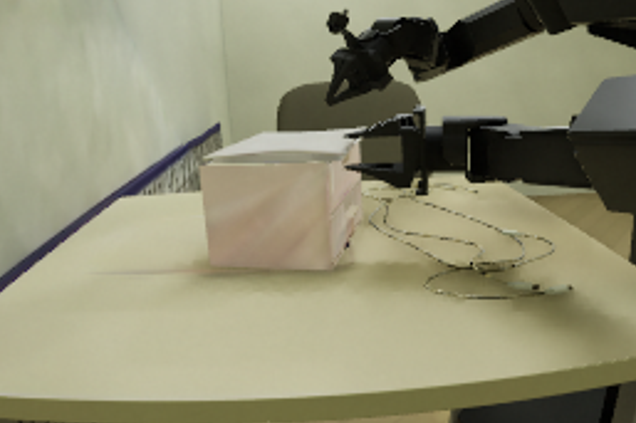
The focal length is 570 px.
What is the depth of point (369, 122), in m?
2.006
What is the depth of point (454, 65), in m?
1.156
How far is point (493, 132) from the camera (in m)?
0.588
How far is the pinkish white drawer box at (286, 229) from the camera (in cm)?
70.3
